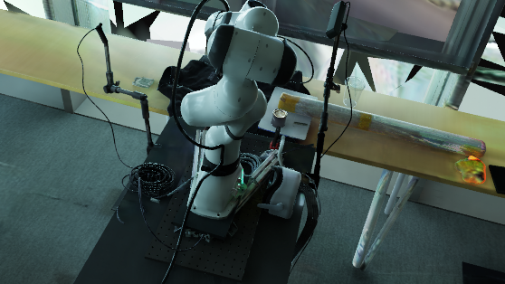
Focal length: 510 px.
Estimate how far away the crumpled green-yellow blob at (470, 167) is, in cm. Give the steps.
Physical span ≈ 11.4 cm
Endpoints: (464, 159), (482, 183)
Span in the image = √((482 − 464)² + (183 − 159)²) = 30 px
Distance = focal length × physical span / span in the image = 510 × 11.4 / 30 = 193.8 cm
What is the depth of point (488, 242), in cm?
259.4
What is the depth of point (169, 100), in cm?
217.4
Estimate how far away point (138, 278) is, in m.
1.48
